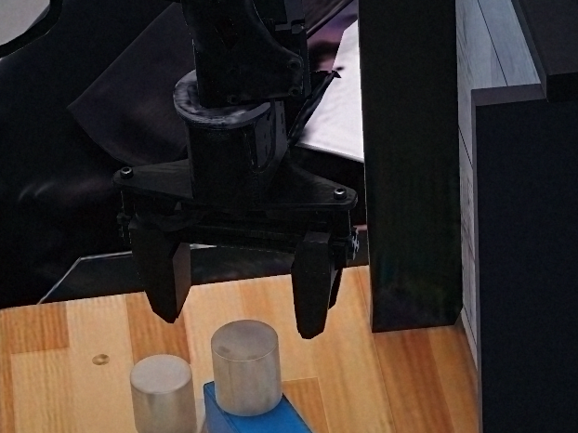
Operator: How far away does the wooden cylinder at x=257, y=380 sit from the point where this was shot in cm? Number only.
Robot: 118
Operator: Is the point at x=11, y=34 more than 100 centimeters from where the picture was taken?
Robot: yep
Operator: For this image, determine the depth of the point at x=442, y=426. Answer in cm. Number only.
Robot: 136
Operator: From where this photo was taken, how far away is the point at x=206, y=48 in cm? Number only.
Robot: 108
Operator: Any idea how far the point at x=59, y=350 is from the wooden cylinder at x=257, y=380 in cm? Number only.
Robot: 27
Operator: Farther one, the point at x=229, y=105 or the point at x=59, y=350?
Robot: point at x=59, y=350
Operator: From the camera's point of view, is the point at x=19, y=373 or the point at x=262, y=157 farther away?
Robot: point at x=19, y=373
Operator: Say how far the point at x=19, y=373 is from the point at x=442, y=426. Answer in cm. Number only.
Robot: 22
